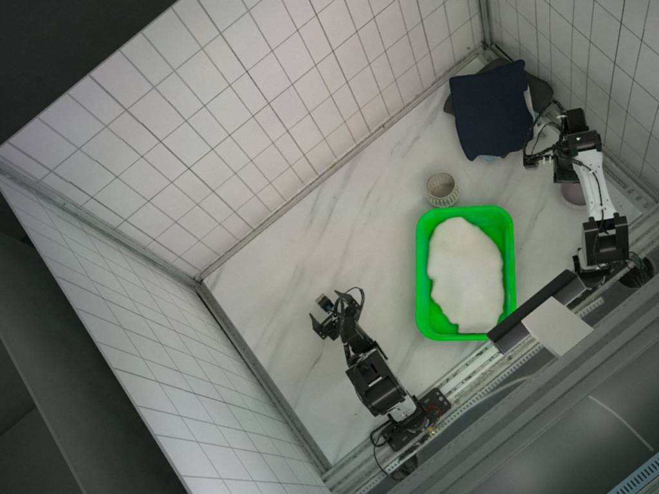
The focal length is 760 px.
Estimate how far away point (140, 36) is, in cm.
152.5
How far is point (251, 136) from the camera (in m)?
2.022
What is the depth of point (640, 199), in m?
2.101
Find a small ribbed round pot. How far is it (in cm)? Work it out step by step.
Location: (445, 189)
Endpoints: (426, 190), (459, 190)
Apparent size = 459 − 426 = 33 px
True size ≈ 9.6 cm
Depth = focal length × true size ÷ apparent size = 760 × 9.6 ÷ 33 = 221.1 cm
